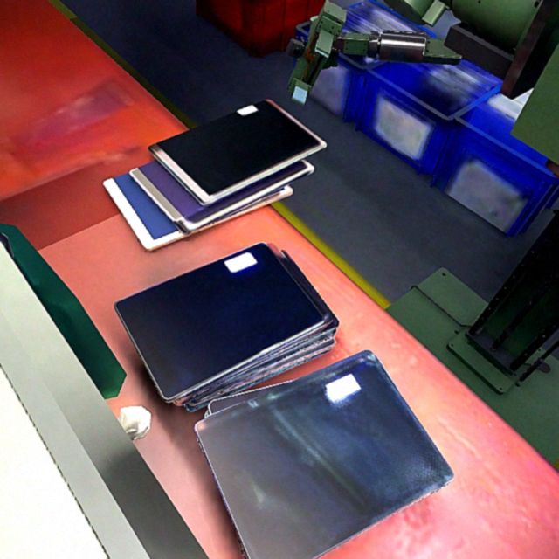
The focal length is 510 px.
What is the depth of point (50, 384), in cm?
27.3
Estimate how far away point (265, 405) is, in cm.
57.7
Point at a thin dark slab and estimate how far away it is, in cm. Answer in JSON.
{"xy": [226, 394], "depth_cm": 68.4}
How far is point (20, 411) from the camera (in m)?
0.237
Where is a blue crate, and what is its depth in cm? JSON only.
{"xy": [517, 189], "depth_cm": 178.1}
